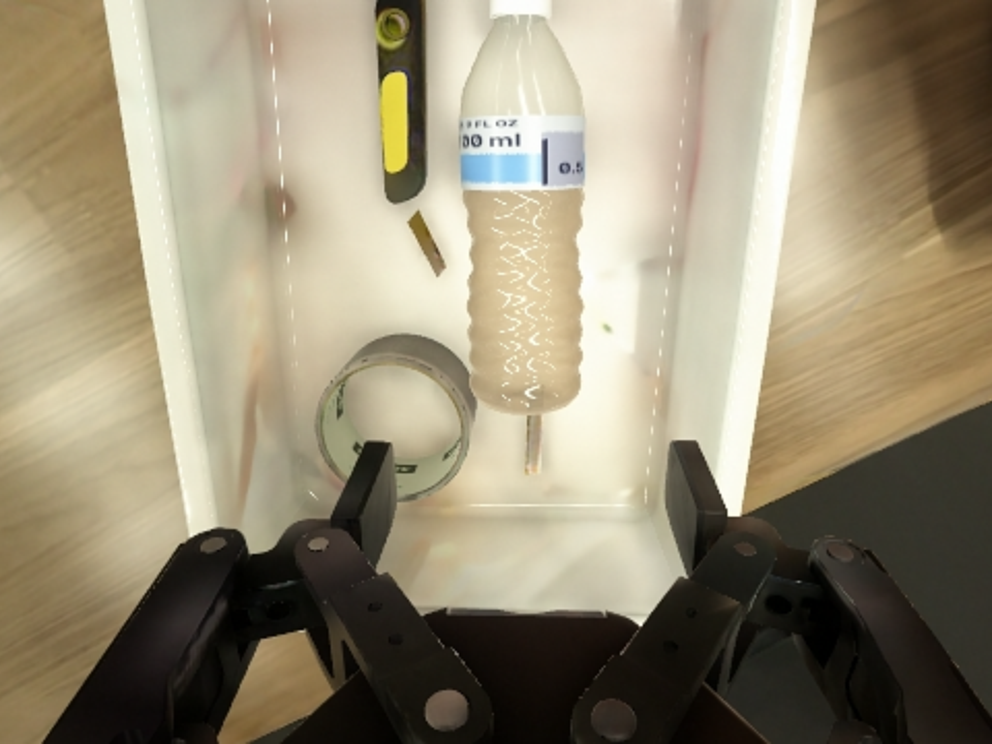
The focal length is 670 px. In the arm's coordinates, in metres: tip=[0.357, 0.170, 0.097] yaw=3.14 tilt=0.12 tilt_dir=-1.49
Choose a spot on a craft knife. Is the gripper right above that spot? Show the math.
Craft knife: at (404, 160)
Where the gripper would land: (528, 330)
Offset right in the image ~ -0.064 m
Offset up in the image ~ 0.079 m
Image right, in the arm's axes = (cos(yaw), sin(yaw)) = (cos(3.14), sin(3.14)) = (-1.000, 0.002)
Image up, in the arm's axes = (-sin(yaw), cos(yaw)) = (-0.002, -1.000)
Move = offset right * image right + offset up * image up = -0.064 * (-1.000, 0.002) + 0.079 * (-0.002, -1.000) = (0.064, -0.079) m
New position = tip + move = (0.357, 0.170) + (0.064, -0.079) = (0.421, 0.091) m
Distance to move = sqrt(0.064**2 + (-0.079)**2) = 0.102 m
Lined up (within 0.02 m)? 0.102 >= 0.02, so no
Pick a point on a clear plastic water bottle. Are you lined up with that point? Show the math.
Clear plastic water bottle: at (519, 125)
Where the gripper would land: (528, 330)
Offset right in the image ~ -0.003 m
Offset up in the image ~ 0.094 m
Image right, in the arm's axes = (cos(yaw), sin(yaw)) = (cos(3.14), sin(3.14)) = (-1.000, 0.002)
Image up, in the arm's axes = (-sin(yaw), cos(yaw)) = (-0.002, -1.000)
Move = offset right * image right + offset up * image up = -0.003 * (-1.000, 0.002) + 0.094 * (-0.002, -1.000) = (0.003, -0.094) m
New position = tip + move = (0.357, 0.170) + (0.003, -0.094) = (0.360, 0.076) m
Distance to move = sqrt(0.003**2 + (-0.094)**2) = 0.094 m
Lined up (within 0.02 m)? 0.094 >= 0.02, so no
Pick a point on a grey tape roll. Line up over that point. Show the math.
Grey tape roll: at (443, 470)
Where the gripper would land: (528, 330)
Offset right in the image ~ -0.048 m
Offset up in the image ~ -0.087 m
Image right, in the arm's axes = (cos(yaw), sin(yaw)) = (cos(3.14), sin(3.14)) = (-1.000, 0.002)
Image up, in the arm's axes = (-sin(yaw), cos(yaw)) = (-0.002, -1.000)
Move = offset right * image right + offset up * image up = -0.048 * (-1.000, 0.002) + (-0.087) * (-0.002, -1.000) = (0.048, 0.087) m
New position = tip + move = (0.357, 0.170) + (0.048, 0.087) = (0.405, 0.257) m
Distance to move = sqrt(0.048**2 + 0.087**2) = 0.099 m
Lined up to begin with (within 0.02 m)? 0.099 >= 0.02, so no
